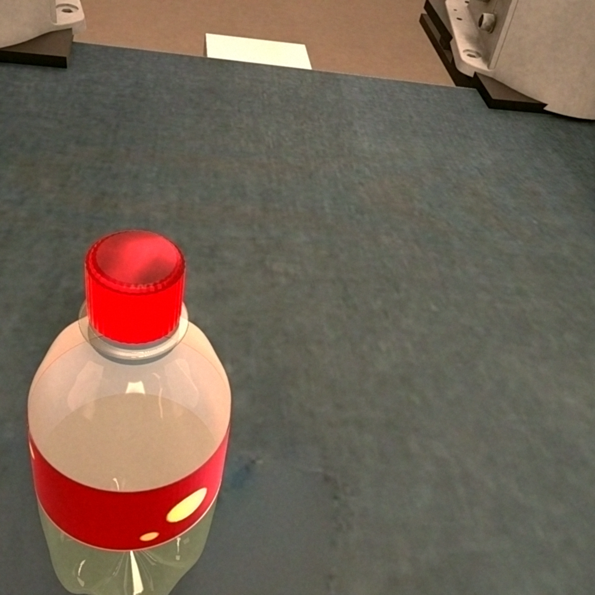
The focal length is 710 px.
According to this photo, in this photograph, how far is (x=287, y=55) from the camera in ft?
2.239

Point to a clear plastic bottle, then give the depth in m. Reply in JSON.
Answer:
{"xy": [128, 421], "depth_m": 0.174}

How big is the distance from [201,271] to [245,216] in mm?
57

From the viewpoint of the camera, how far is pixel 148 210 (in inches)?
16.06

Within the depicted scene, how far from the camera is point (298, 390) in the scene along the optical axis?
0.332m

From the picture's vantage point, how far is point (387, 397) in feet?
1.111

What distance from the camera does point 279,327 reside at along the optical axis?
0.359m

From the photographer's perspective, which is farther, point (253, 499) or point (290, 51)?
point (290, 51)

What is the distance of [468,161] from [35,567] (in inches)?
15.37

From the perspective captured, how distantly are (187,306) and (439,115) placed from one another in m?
0.298

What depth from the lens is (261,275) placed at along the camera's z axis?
385 mm

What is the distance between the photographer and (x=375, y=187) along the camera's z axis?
46.6 centimetres

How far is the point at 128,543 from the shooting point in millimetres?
199

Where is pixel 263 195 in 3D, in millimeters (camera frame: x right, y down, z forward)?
(-21, -63, 438)

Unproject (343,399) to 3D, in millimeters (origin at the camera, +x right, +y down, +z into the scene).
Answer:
(22, 48, 333)

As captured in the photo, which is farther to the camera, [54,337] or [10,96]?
[10,96]

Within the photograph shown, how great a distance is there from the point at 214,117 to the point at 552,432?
0.997 feet

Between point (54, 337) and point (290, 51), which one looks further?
point (290, 51)
